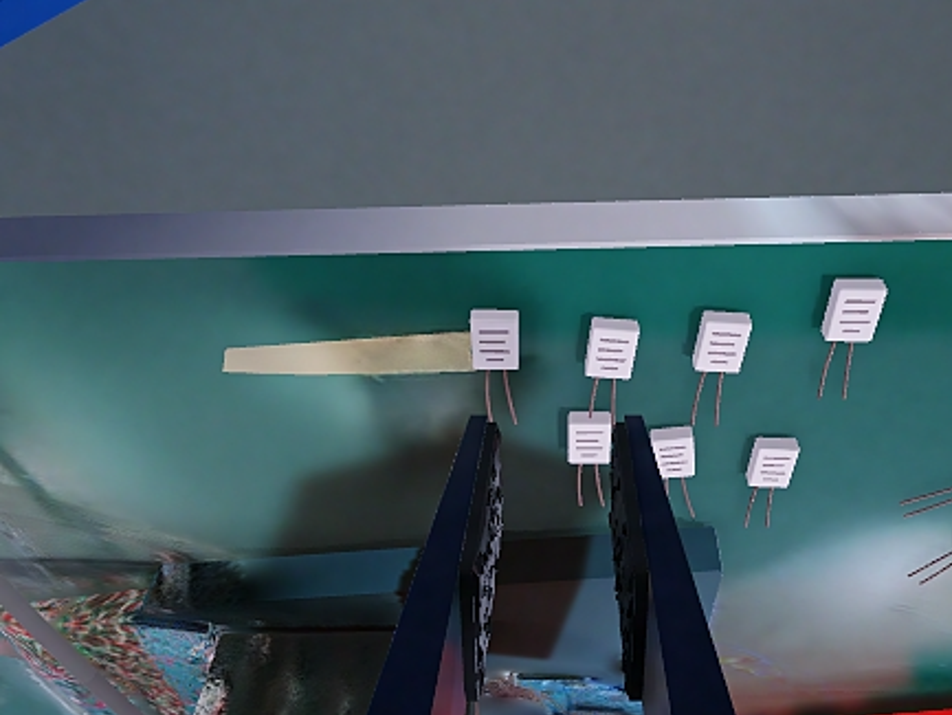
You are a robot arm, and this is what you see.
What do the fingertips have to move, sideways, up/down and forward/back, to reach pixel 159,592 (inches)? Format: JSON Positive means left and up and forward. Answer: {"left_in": 4.6, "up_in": -2.6, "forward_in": 1.8}
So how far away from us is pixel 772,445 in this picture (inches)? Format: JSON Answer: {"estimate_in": 8.3}
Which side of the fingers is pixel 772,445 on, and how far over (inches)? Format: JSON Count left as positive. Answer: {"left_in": -2.2}
